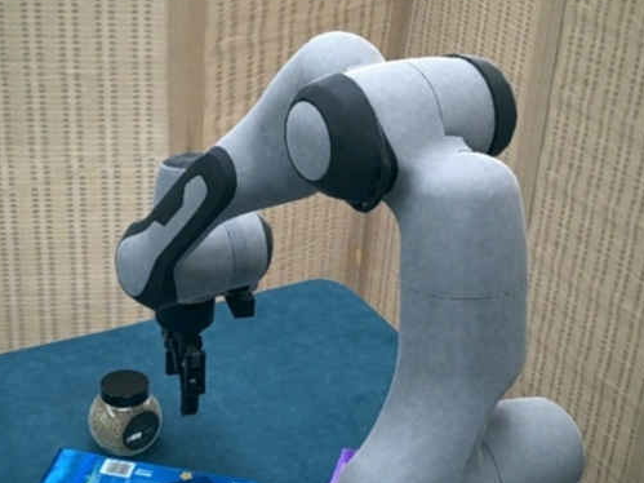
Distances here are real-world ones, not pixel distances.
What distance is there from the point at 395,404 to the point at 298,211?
4.990 feet

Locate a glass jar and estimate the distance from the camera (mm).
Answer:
[123,425], 1619 mm

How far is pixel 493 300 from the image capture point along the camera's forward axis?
1.009 metres

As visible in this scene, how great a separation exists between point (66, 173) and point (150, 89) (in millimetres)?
221

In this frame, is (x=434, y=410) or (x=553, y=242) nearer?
(x=434, y=410)

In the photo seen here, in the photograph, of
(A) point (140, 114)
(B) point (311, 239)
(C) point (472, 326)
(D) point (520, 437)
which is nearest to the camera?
(C) point (472, 326)

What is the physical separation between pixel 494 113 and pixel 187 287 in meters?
0.434

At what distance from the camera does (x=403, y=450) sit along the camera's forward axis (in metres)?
1.038

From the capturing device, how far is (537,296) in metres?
2.283

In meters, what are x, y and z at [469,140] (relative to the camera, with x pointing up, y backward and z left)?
(0.088, -1.064, -0.127)

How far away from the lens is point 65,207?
89.25 inches

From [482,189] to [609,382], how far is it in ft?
4.044

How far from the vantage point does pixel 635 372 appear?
6.777 ft

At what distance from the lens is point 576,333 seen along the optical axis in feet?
7.201

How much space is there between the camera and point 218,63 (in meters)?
2.246

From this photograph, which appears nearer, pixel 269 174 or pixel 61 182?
pixel 269 174

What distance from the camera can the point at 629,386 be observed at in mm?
2086

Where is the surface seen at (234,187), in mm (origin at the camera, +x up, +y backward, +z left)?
(53, -1209, 87)
